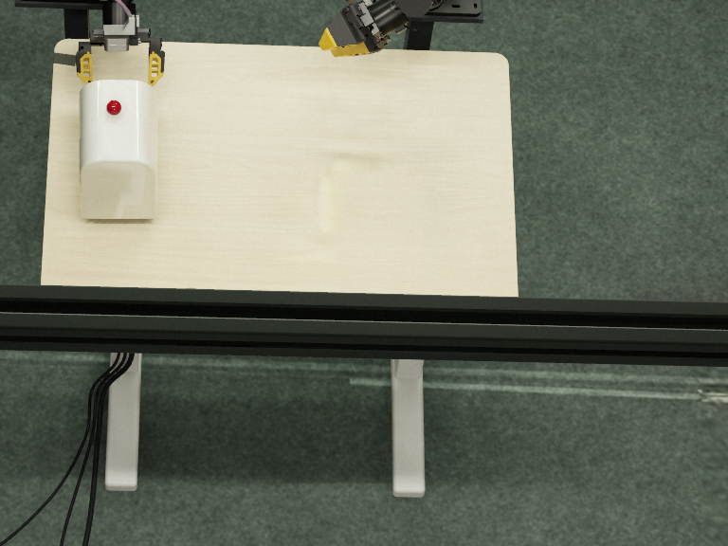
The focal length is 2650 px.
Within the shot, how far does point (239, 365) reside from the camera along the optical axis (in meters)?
5.11

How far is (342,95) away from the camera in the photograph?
463.5cm

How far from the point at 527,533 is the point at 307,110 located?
946 mm

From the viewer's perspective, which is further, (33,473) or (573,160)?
(573,160)

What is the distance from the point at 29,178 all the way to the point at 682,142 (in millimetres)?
1327

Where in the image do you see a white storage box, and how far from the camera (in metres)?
[126, 105], 4.343 metres

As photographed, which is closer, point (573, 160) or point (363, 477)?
point (363, 477)

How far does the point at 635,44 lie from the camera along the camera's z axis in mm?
5537

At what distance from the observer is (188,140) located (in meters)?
4.57

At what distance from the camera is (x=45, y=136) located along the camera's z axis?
5.33 metres

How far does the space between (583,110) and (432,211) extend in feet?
3.28

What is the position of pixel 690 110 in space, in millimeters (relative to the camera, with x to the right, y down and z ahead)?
(673, -335, 5467)

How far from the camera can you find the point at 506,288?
447.2 centimetres

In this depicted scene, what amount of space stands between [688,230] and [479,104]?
2.766ft

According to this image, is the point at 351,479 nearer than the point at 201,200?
No

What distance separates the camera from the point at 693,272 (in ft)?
17.32

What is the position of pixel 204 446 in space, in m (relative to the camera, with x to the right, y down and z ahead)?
(-0.302, 0.329, 5.020)

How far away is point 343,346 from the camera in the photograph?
2636 millimetres
